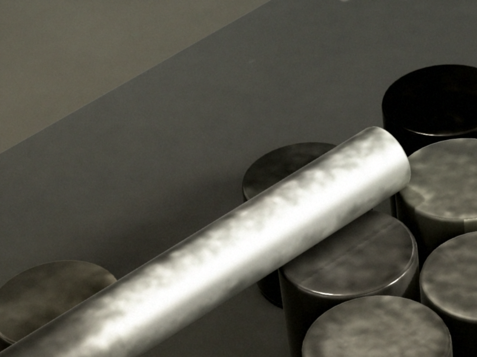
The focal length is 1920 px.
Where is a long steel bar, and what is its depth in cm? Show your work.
Position in the image: (267, 225)
Edge pixels: (191, 235), (230, 299)
Apparent span = √((230 - 191)² + (299 - 235)²) = 75 px
True span ≈ 2.2 cm
Depth = focal length × true span / apparent span = 1920 × 2.2 / 75 = 56.3 cm
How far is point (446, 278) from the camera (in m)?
0.57
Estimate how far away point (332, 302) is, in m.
0.57
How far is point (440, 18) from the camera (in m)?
0.78
